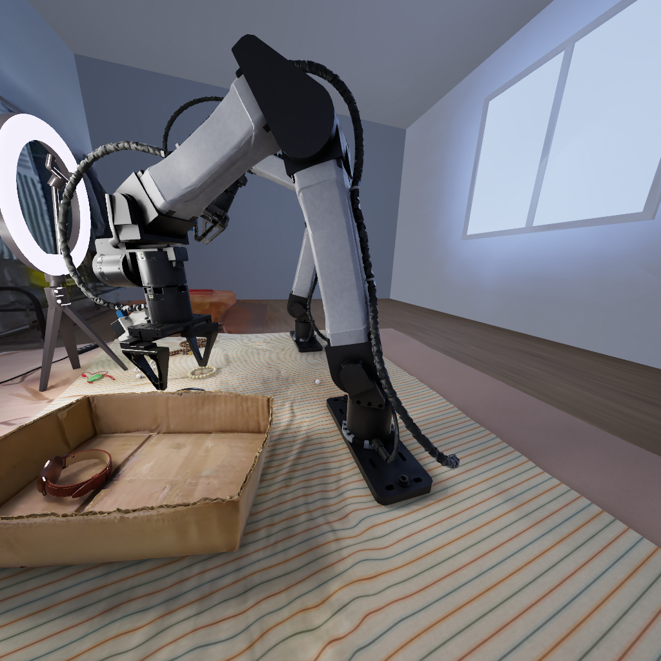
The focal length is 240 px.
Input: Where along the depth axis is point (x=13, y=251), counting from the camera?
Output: 36.9 cm
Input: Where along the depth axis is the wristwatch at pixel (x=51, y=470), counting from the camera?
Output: 24.4 cm
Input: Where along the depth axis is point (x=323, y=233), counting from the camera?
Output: 27.0 cm
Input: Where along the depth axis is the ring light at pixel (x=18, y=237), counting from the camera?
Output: 35.7 cm
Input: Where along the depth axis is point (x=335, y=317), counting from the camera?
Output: 28.7 cm
